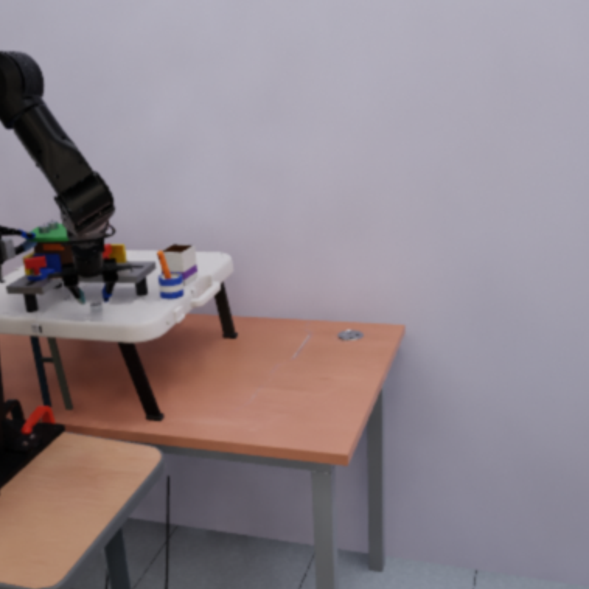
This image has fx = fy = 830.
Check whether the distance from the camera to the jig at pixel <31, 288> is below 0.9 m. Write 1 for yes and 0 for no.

0

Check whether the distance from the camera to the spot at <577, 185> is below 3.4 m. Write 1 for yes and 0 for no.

1

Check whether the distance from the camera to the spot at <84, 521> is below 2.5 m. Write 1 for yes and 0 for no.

1

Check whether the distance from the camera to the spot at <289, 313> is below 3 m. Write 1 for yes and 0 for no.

1

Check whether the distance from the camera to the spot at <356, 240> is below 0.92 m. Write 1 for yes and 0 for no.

0

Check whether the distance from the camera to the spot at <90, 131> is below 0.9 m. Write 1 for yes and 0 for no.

0

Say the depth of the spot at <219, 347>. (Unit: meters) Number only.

2.07

